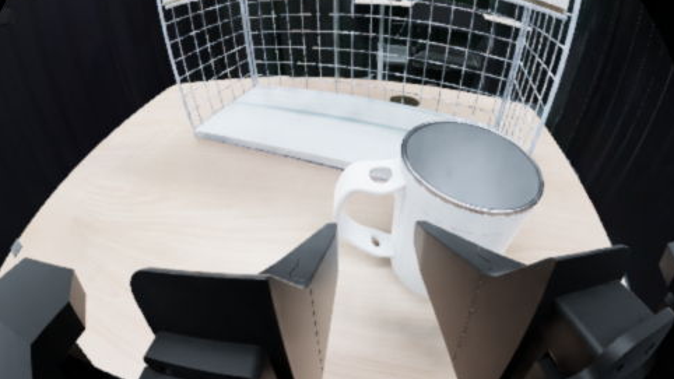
wrist-cam end effector alignment to the wire rack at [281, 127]: Left: 0.09 m / up: 0.02 m
the white mug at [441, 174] left or right of hand: Right
TCP correction for the surface at [389, 270]: Right: 0.02 m / down: 0.07 m
lateral correction for the surface at [133, 231]: Left: 0.24 m
claw tip to the surface at [445, 354] distance: 0.11 m
Up or down in image to aim the fingers at the surface at [133, 231]: Down
